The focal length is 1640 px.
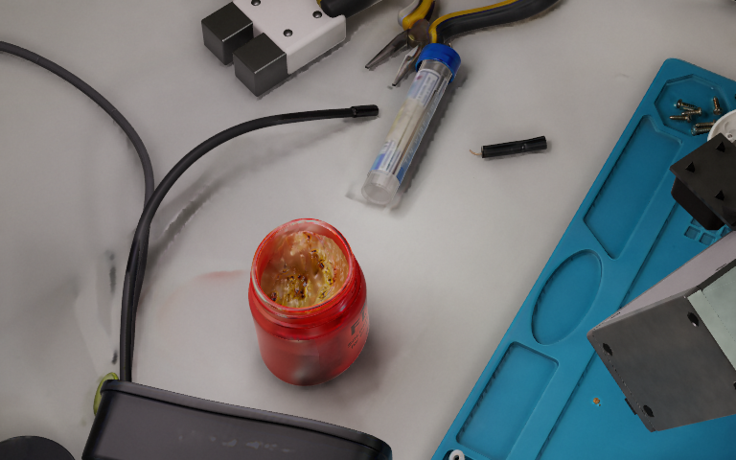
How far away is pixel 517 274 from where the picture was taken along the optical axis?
0.81 meters

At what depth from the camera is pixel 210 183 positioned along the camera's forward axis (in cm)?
84.6

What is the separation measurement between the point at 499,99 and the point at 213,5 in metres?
0.17

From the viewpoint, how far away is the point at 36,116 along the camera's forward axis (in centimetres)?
87.2

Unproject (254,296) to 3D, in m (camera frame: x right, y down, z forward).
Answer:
(-0.052, 0.030, 0.747)

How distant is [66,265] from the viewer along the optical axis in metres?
0.82

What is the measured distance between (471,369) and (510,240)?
7.6 centimetres

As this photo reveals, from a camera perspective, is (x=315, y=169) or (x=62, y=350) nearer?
(x=62, y=350)

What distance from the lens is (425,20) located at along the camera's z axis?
887 mm

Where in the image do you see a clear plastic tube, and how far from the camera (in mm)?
[420,96], 848 mm

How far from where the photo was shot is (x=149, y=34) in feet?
2.95

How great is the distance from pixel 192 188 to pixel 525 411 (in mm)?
210

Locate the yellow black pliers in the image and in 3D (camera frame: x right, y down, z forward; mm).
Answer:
(483, 15), at (62, -116, 884)

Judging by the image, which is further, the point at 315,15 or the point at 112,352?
the point at 315,15

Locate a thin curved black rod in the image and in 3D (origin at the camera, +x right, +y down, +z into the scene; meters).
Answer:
[362,111], at (-0.003, -0.062, 0.857)

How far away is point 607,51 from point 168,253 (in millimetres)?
262

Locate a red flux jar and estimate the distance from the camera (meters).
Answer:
(323, 284), 0.752 meters

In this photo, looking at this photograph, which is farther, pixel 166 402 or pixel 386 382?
pixel 386 382

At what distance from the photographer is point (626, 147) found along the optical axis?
848mm

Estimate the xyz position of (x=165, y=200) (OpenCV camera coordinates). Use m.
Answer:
(-0.104, -0.015, 0.841)

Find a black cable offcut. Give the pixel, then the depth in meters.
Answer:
(497, 150), 0.845 meters

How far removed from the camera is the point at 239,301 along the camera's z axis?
2.650 ft
